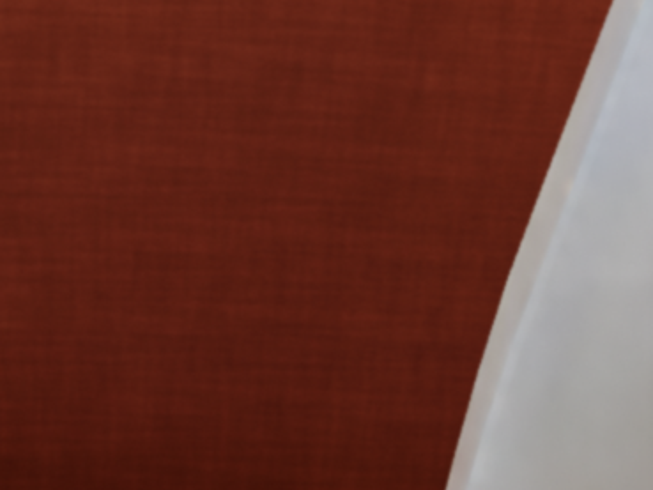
The distance between the lens and the point at [499, 163] is 116 centimetres.
The z-distance from the camera to the point at [161, 287] is 121 centimetres.
The z-distance from the camera to the point at [195, 191] is 118 centimetres.
